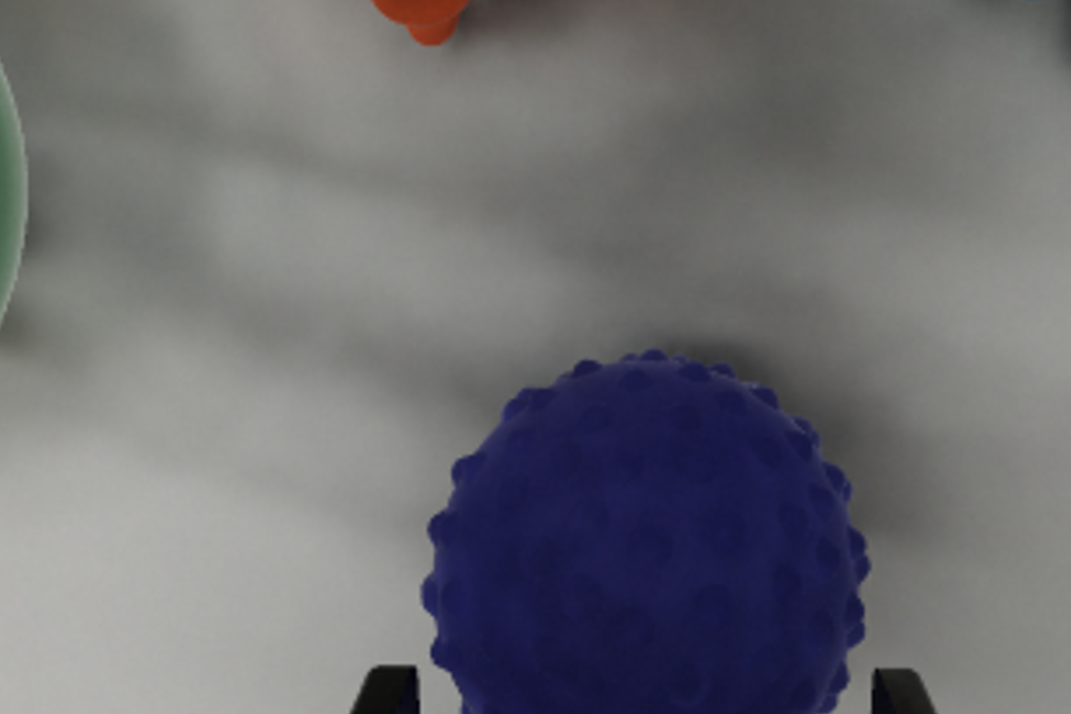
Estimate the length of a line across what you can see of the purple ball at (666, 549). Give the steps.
Physical span ≈ 7.9 cm
Edge pixels: (434, 549), (867, 549)
Span in pixels = 867 − 434 = 433 px
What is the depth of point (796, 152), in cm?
24.6
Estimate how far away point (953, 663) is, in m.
0.273
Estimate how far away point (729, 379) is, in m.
0.216
